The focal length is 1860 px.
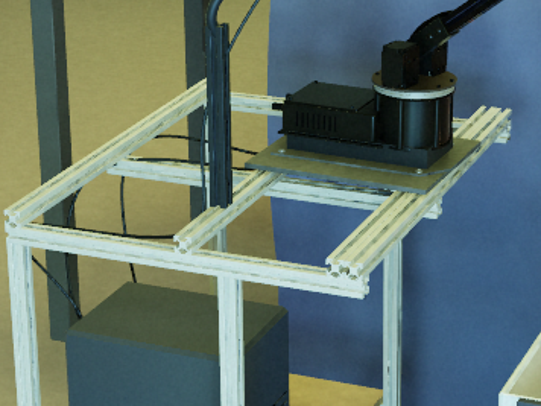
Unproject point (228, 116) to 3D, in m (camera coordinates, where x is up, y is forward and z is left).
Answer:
(0.095, 2.037, 0.046)

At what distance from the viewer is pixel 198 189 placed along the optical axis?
11.800 ft

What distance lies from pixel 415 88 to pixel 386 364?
1.836 feet

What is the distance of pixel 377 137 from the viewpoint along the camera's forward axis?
2.16m

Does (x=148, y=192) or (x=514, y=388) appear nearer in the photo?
(x=514, y=388)

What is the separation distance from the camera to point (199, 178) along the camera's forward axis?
7.374ft

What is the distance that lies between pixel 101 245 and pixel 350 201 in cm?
31.3

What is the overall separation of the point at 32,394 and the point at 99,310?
13.7 cm

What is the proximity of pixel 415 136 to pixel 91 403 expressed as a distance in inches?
19.35

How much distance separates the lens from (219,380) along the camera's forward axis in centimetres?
210.7

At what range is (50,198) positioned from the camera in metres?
2.14

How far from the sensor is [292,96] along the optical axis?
2204 mm

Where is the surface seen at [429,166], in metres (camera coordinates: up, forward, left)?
(0.042, 2.145, -0.183)

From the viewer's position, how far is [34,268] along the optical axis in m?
3.46

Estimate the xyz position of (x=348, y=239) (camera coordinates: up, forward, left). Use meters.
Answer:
(-0.039, 1.974, -0.083)

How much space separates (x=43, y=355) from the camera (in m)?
3.11

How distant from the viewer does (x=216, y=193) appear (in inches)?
81.38

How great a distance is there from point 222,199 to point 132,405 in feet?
0.93

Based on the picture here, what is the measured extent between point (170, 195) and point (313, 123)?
163.9cm
